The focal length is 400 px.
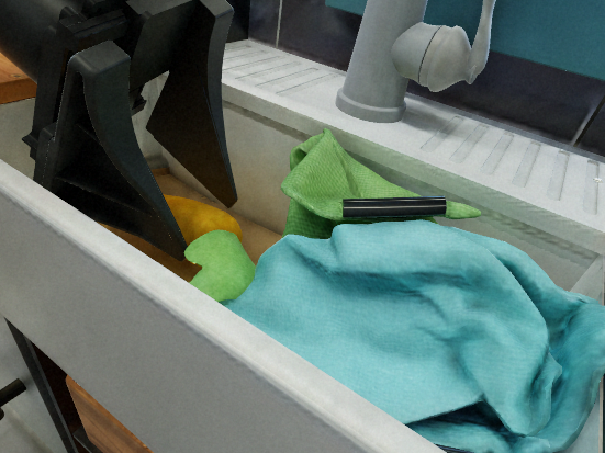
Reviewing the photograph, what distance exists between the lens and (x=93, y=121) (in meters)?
0.162

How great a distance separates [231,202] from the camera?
0.275 m

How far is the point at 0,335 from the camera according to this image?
1.176ft

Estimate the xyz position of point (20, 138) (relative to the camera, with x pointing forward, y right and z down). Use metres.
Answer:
(0.253, -0.179, -0.056)

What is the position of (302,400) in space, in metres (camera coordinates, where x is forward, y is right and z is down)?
(0.118, 0.000, 0.052)

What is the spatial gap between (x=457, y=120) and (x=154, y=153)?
251 mm

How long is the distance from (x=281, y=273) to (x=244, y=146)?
0.445 feet

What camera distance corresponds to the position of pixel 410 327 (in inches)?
7.41

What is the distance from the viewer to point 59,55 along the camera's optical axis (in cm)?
16.6

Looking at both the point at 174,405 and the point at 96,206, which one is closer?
the point at 174,405

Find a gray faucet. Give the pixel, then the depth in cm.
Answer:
[452, 47], 23.3 cm

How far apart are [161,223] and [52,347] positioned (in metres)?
0.118

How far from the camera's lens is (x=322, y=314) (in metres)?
0.201

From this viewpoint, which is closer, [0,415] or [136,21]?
[136,21]

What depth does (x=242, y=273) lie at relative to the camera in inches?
8.68

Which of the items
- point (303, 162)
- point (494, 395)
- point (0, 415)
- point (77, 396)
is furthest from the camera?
point (0, 415)

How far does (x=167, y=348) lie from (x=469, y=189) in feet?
0.579

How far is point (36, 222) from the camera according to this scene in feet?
0.558
